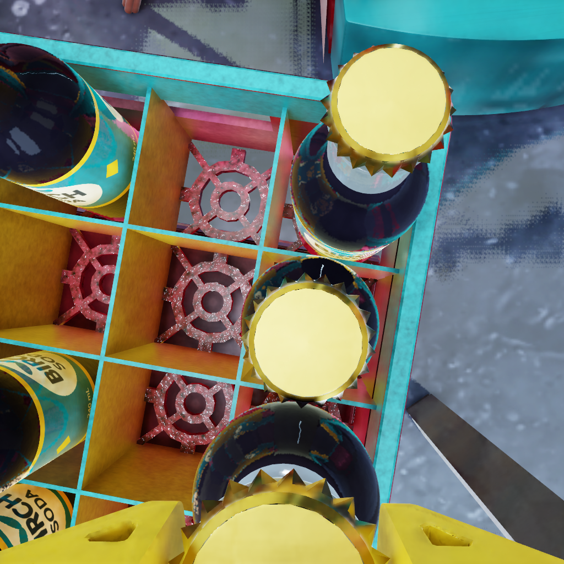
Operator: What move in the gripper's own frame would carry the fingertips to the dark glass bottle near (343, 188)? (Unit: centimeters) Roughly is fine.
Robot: Right: 2 centimeters; up: 3 centimeters; forward: 10 centimeters
